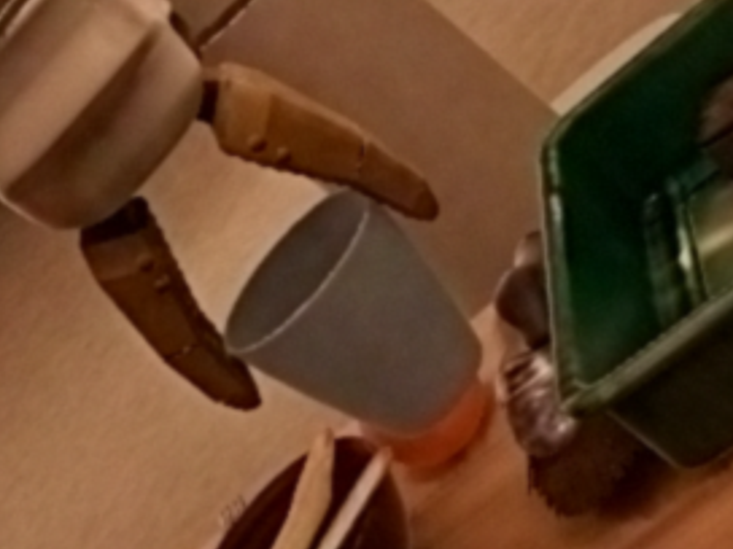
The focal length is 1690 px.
The camera sees the translucent cup at 375,300 at a depth of sixty-two centimetres.
Pixel 521,278 lies at roughly eighty-nine centimetres from the camera.
Looking at pixel 114,291 and the banana peel at 313,507, the camera sits closer to pixel 114,291.
Along the camera's viewing axis, pixel 381,130 is one hundred twenty-three centimetres out.
Of pixel 346,68 and pixel 666,203, the lower depth value goes to pixel 666,203.
